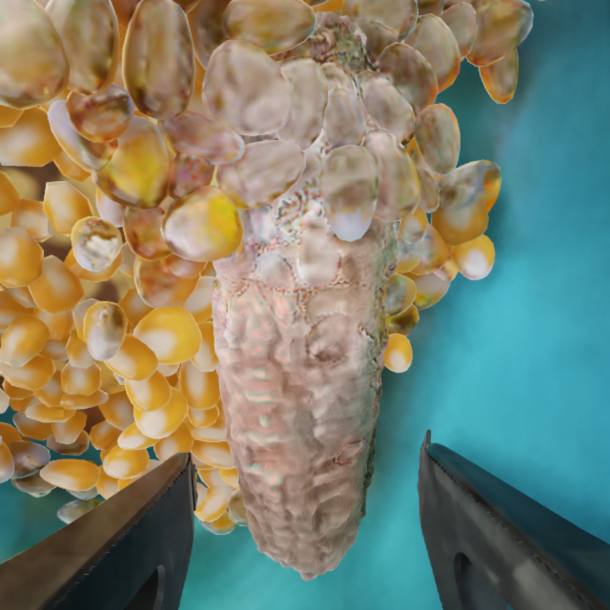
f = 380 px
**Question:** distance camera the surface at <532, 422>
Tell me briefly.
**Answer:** That's 3.0 in.

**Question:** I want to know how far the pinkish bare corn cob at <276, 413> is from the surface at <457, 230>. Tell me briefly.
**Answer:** approx 2.0 in

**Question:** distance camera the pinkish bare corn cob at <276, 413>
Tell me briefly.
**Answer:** About 2.6 in.

